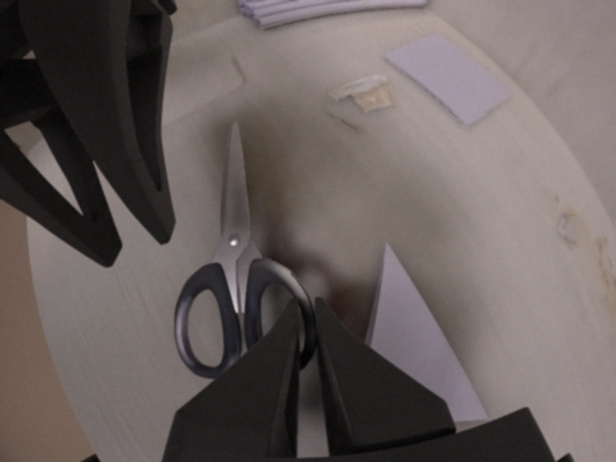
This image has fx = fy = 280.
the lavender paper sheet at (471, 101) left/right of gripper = right
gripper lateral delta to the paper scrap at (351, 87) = right by 3.9 cm
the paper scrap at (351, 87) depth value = 19.2 cm
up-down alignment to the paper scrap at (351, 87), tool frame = up by 9.6 cm
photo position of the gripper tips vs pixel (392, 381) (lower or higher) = higher
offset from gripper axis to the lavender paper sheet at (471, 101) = right by 14.6 cm, then up by 9.7 cm
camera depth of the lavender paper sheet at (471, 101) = 19.2 cm
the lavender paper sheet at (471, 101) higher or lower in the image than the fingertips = higher
